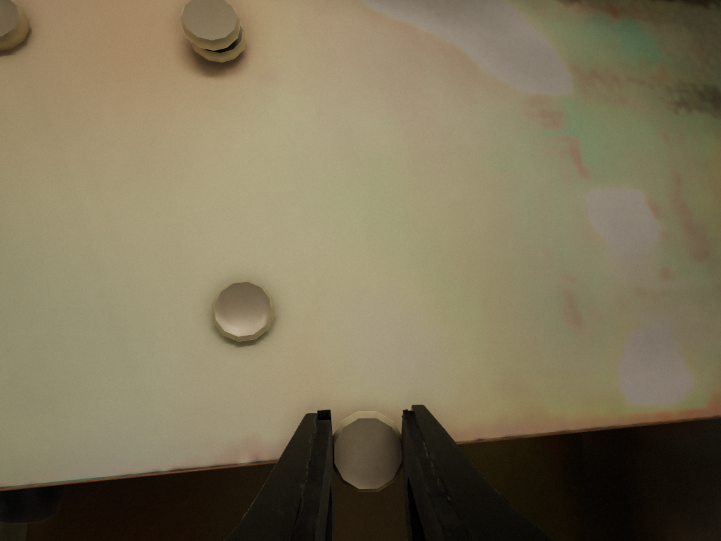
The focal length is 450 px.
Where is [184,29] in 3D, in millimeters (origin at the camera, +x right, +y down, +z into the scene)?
(-49, -67, 126)

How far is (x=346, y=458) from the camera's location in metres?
0.094

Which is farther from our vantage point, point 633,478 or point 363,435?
point 633,478

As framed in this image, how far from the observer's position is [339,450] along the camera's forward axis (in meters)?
0.094

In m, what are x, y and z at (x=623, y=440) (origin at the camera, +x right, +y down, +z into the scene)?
(0.466, 0.303, 0.806)

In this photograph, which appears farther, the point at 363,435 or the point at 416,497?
the point at 363,435

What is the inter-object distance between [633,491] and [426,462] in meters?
0.903

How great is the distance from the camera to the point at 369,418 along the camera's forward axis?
0.095 meters

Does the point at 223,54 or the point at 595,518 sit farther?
the point at 595,518

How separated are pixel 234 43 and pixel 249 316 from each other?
80 millimetres

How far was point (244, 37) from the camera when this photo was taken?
0.135 m

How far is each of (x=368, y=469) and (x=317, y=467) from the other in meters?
0.026

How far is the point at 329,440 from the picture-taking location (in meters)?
0.086

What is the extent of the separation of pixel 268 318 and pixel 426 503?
0.066 m

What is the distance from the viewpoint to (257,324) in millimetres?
117

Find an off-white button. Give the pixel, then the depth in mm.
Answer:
[373, 459], 94 mm

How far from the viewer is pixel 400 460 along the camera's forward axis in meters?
0.094

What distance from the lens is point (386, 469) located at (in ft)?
0.309
